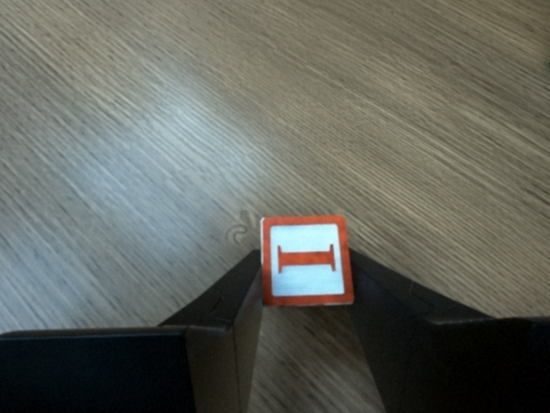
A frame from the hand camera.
> How far does the spot at 332,334 lie from the point of view of this shot? A rough figure will do.
Judging by eye, the spot at 332,334 is 12 cm from the camera.
> Pick the farther one: the spot at 548,121 or the cube located at 299,262.
Of the spot at 548,121 and the cube located at 299,262, the one with the larger depth is the spot at 548,121.
> Distance of the spot at 466,287 from camera < 7 cm? Answer yes or no.
No
> Depth to the spot at 235,131, please. A rough figure will do.
The estimated depth of the spot at 235,131 from the camera is 16 cm.
> camera to the spot at 73,50 distance pls
A rough figure will do.
Along the camera's viewing axis, the spot at 73,50 is 17 cm out.
> Tell me the distance from the viewpoint to the spot at 408,13. A rough figure will do.
The camera is separated from the spot at 408,13 by 19 cm.
